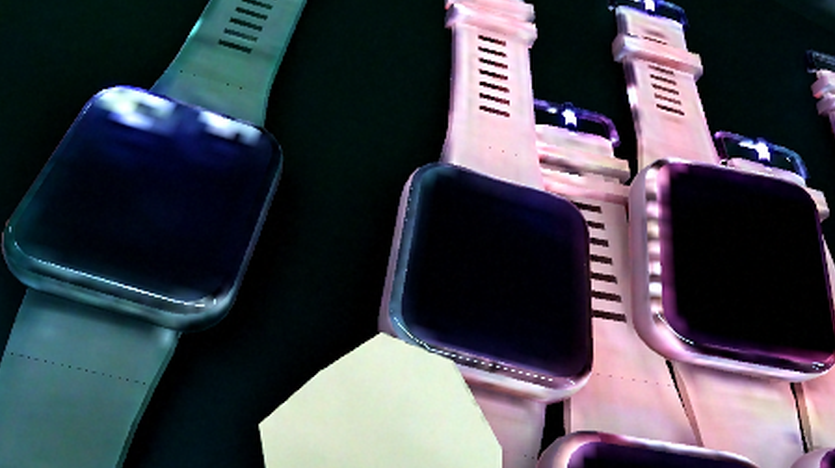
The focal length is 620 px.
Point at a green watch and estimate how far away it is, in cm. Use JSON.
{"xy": [159, 246], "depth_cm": 10.1}
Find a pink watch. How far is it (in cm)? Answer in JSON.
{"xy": [748, 260], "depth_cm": 12.2}
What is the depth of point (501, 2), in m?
0.171
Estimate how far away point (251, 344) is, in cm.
10.9
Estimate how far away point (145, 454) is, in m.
0.096
